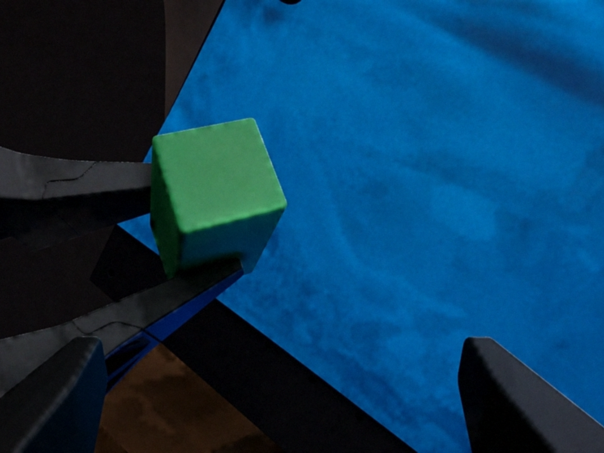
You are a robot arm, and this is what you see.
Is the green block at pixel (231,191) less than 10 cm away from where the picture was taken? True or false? False.
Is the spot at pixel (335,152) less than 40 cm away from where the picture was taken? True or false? True.
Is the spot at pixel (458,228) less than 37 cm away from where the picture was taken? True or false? True.
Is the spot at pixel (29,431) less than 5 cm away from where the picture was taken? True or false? False.
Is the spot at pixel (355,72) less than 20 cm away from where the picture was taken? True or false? False.
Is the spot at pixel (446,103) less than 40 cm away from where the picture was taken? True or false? True.
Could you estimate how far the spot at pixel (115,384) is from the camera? 20.4 cm.
